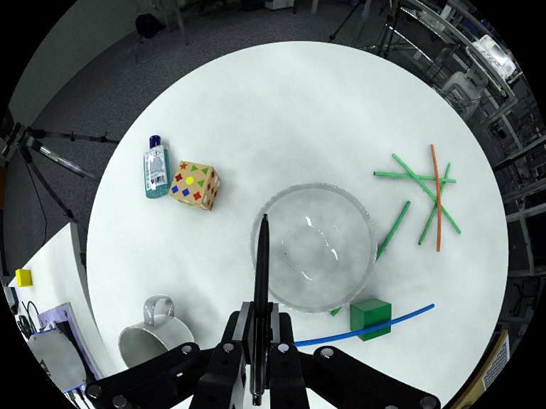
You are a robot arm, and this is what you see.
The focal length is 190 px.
Quick one: lateral offset from the jaws to the teal sanitizer bottle at (158,180)? 17.4 cm left
Report the depth value at the teal sanitizer bottle at (158,180). 26.9 cm
Teleop check — nudging the hand 30 cm forward, would it still be short of the orange straw at (438,221)? No
